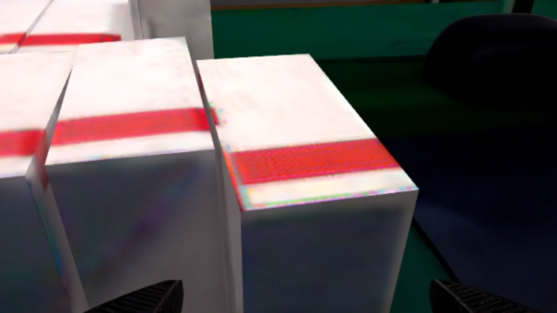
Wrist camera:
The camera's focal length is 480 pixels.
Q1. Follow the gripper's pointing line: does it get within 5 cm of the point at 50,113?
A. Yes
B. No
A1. B.

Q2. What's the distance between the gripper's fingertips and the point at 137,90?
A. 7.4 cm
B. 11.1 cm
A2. B.

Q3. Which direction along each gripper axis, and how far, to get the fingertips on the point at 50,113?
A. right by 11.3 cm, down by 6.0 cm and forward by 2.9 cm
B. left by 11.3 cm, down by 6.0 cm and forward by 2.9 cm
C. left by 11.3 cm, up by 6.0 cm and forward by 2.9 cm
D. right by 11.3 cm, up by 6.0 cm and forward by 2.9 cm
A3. C.

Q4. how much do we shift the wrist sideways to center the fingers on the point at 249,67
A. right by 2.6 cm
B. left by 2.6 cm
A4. B.

